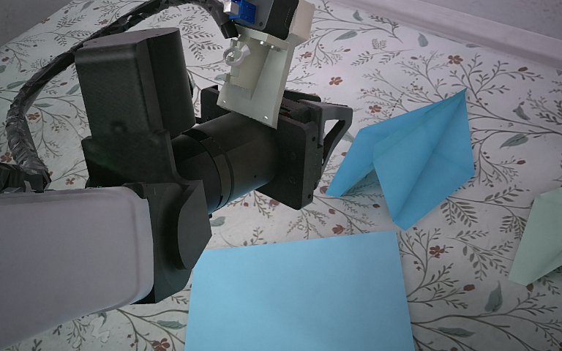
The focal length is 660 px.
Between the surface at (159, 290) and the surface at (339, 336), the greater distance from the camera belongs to the surface at (339, 336).
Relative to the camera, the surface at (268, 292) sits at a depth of 606 millimeters.
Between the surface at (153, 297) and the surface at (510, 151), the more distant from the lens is the surface at (510, 151).
